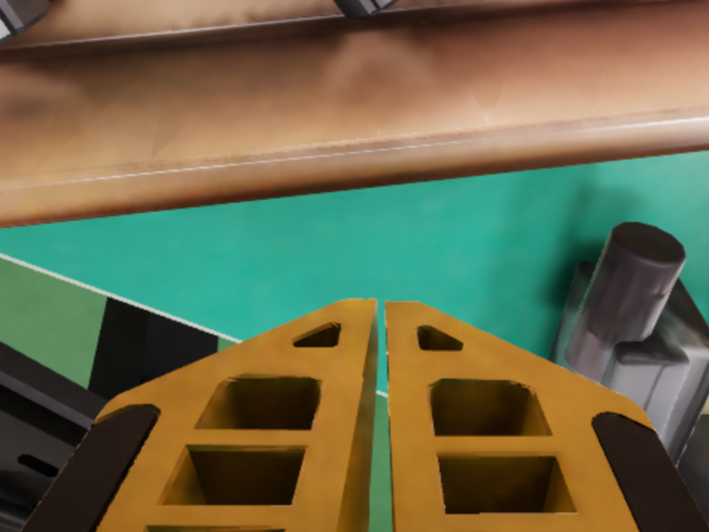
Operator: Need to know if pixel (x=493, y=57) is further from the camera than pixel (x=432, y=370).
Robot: Yes
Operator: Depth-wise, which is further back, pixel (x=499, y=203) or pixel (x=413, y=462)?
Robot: Pixel (x=499, y=203)
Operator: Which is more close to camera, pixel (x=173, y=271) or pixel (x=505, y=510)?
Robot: Pixel (x=505, y=510)
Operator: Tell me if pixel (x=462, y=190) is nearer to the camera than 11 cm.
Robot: No
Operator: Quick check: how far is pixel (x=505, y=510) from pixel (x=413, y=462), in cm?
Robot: Approximately 1.4 cm
